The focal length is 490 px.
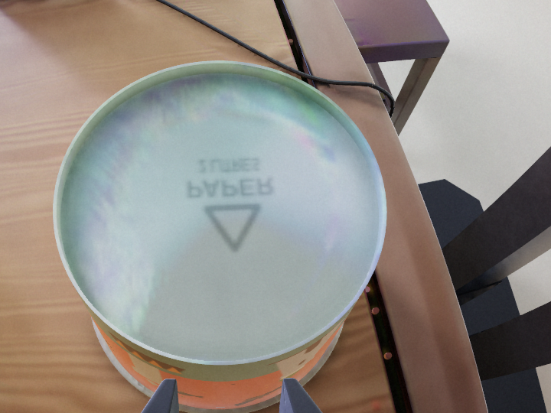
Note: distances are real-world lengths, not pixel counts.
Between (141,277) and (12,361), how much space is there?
6.49 inches

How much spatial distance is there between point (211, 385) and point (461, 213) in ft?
2.769

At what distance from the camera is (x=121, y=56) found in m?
0.372

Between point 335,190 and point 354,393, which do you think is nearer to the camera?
point 335,190

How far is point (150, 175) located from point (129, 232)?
2.5 cm

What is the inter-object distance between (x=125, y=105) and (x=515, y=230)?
0.305 metres

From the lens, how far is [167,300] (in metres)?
0.170

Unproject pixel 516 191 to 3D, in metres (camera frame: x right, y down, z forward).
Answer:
(0.187, -0.007, 0.347)

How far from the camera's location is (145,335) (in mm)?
164

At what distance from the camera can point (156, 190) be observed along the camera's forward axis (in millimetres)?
187

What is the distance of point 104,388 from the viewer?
269mm

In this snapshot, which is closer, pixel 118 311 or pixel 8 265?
pixel 118 311

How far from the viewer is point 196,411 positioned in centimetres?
26.7

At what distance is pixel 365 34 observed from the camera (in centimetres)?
85.3

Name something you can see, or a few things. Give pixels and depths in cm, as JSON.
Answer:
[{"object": "orange paper cup", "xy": [203, 241], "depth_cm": 18.1}]

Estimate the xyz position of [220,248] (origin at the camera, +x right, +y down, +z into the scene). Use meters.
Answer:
(-0.020, 0.016, 0.181)

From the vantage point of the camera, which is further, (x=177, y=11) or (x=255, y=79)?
(x=177, y=11)

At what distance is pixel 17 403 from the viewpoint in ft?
0.839
